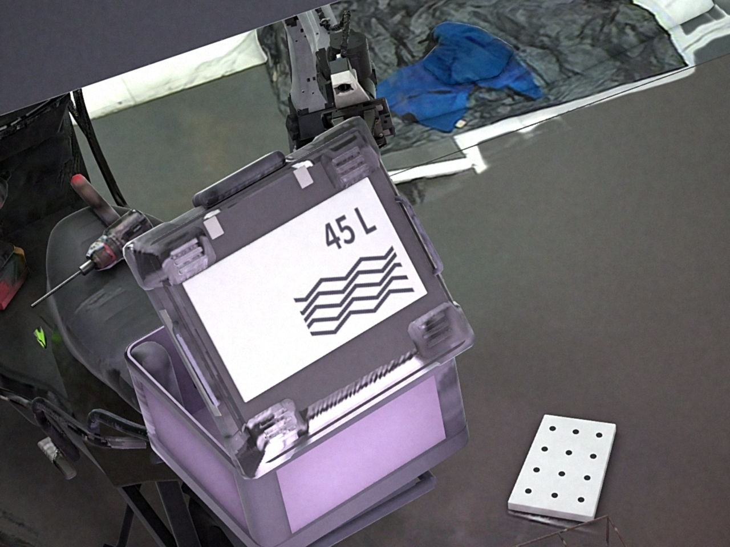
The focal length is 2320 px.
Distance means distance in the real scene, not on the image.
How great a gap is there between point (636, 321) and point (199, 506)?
120.2cm

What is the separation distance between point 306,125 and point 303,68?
0.115m

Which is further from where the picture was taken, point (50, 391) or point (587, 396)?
point (587, 396)

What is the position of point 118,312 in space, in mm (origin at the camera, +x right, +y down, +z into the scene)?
(-426, 67, 4014)

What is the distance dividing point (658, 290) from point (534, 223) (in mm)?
342

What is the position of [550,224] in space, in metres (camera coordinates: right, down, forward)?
(0.416, -0.111, 5.223)

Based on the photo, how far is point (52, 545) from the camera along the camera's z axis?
4.684 metres

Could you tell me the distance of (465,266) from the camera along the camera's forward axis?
16.890 feet

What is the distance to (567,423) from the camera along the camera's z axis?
478.6cm

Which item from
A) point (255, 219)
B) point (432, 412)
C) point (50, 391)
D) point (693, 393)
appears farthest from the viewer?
point (693, 393)

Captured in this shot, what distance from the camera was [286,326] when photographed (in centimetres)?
328.5

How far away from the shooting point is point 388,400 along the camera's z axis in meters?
3.431

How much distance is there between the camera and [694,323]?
16.360ft

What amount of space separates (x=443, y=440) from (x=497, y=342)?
1.444 m

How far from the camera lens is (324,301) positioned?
130.21 inches

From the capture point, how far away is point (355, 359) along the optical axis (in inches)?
130.74

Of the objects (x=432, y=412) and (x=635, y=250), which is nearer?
(x=432, y=412)
